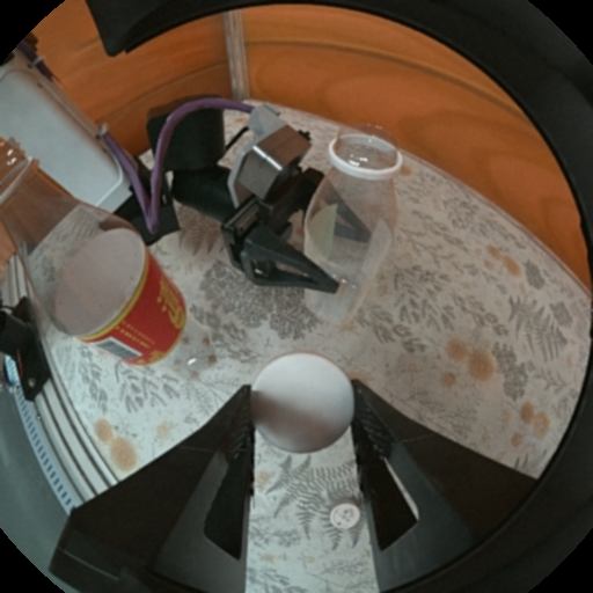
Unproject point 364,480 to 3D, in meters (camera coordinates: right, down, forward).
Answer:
(0.023, 0.061, 0.069)

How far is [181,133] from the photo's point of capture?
171mm

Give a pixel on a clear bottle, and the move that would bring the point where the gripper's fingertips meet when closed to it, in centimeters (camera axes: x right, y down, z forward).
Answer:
[81, 284], offset (-9.4, -4.3, -1.0)

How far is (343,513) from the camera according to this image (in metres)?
0.18

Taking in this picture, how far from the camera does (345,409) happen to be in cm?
8.4

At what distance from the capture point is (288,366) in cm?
8.8

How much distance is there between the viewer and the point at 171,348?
15.9 centimetres

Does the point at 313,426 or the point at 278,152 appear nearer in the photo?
the point at 313,426

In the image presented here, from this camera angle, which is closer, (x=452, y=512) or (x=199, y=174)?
(x=452, y=512)

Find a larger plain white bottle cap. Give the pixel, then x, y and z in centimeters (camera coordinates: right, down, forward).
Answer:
(312,419), at (0.5, 4.3, 8.4)

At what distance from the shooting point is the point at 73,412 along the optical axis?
22.1cm

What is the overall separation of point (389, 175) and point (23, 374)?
518 mm

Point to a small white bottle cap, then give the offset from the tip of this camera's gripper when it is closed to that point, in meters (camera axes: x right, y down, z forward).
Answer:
[342,517], offset (0.040, 0.165, 0.080)

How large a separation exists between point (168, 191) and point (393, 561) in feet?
0.92

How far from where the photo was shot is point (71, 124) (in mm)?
110

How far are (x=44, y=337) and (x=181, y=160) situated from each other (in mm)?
355

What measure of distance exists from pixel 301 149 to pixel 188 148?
0.358ft

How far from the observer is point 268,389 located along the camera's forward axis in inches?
3.38

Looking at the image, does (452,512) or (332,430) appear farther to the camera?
(332,430)

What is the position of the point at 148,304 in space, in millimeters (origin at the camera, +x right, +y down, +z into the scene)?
(-79, 4, 124)
